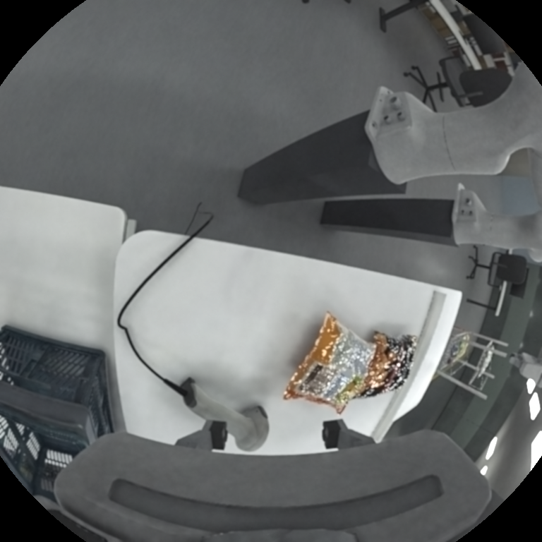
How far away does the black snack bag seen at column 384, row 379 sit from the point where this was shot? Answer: 432 mm
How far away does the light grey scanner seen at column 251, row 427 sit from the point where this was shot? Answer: 272 mm
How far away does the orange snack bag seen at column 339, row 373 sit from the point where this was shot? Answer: 326 mm
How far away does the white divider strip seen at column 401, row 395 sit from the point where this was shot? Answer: 598 mm
